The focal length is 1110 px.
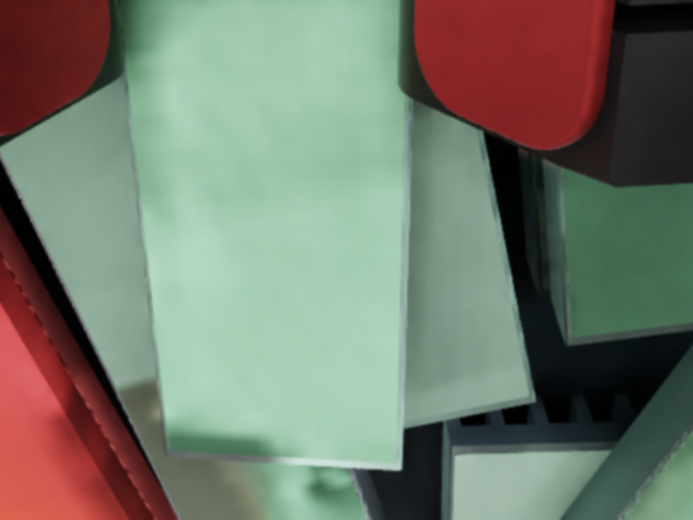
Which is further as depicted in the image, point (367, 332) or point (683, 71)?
point (367, 332)

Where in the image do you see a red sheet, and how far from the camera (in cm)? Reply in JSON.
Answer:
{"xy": [13, 254], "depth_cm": 23.2}

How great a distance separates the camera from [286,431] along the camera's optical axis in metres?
0.194

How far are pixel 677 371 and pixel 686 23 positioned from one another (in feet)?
0.422

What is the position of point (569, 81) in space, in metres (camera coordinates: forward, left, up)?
(0.119, -0.024, 0.019)

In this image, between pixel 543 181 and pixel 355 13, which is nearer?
pixel 355 13

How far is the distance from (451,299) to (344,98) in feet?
0.185

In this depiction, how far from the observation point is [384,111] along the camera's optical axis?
161 mm

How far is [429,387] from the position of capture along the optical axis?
8.42 inches

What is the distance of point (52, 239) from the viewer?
21.7 cm

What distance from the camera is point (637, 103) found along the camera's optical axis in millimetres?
118

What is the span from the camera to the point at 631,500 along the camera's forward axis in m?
0.230

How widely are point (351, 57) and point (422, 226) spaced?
0.047 m

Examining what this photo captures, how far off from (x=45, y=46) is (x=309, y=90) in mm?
41

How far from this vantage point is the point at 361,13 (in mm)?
154

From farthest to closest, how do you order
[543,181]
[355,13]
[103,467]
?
[103,467]
[543,181]
[355,13]

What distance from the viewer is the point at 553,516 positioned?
10.01 inches

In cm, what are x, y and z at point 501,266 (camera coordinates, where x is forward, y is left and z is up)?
(20.1, -2.8, -0.1)
